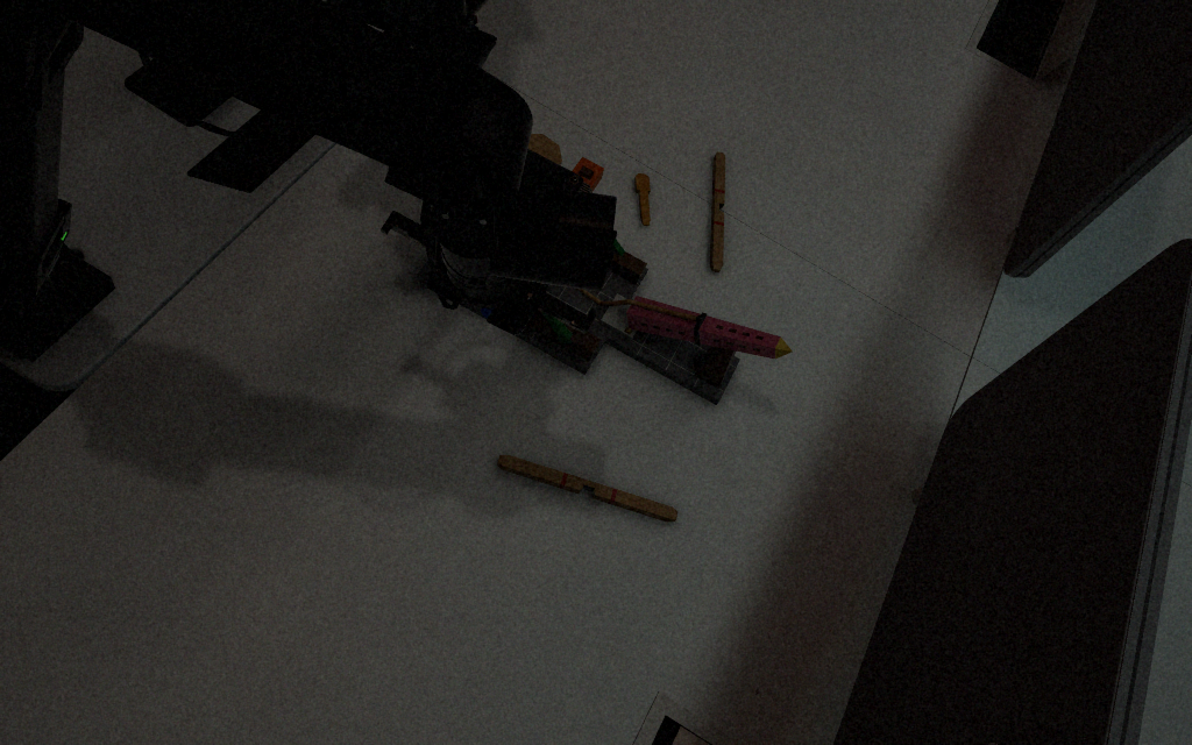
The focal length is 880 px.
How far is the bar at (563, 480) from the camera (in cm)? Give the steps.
Real span ≈ 16.9 cm
Opposite edges: (498, 460), (676, 516)
Span in pixels = √((676 - 498)² + (516 - 460)²) = 187 px
Distance = focal length · real span / span in pixels = 880 · 16.9 / 187 = 79.5 cm
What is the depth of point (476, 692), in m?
0.701
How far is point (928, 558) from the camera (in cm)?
75.7
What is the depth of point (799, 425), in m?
0.889
